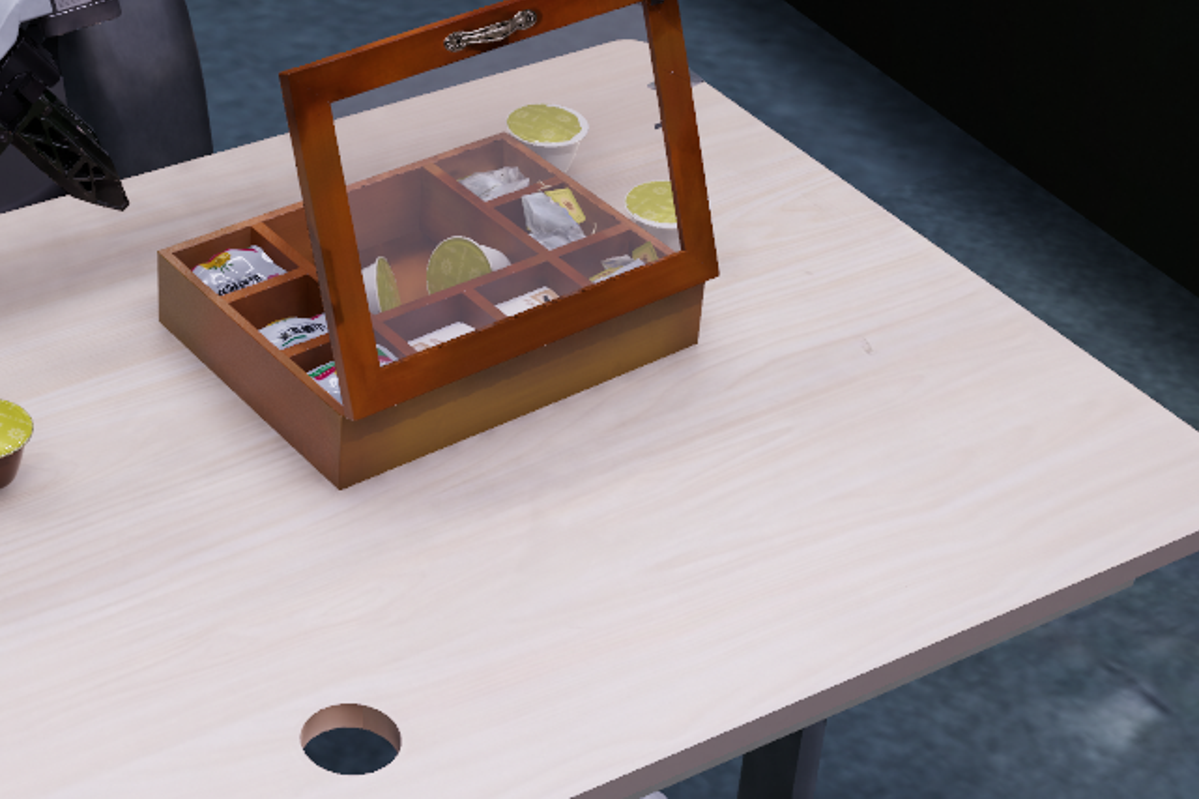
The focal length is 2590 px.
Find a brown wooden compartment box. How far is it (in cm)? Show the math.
Position in the image: (545, 141)
Edges: (166, 327), (701, 155)
Span in pixels = √((701 - 166)² + (327 - 155)²) = 562 px
Physical span ≈ 32.5 cm
Distance from the camera = focal length · physical span / span in pixels = 2590 · 32.5 / 562 = 149.8 cm
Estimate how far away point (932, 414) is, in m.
1.477
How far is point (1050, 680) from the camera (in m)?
2.195
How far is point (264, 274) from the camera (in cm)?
152.1
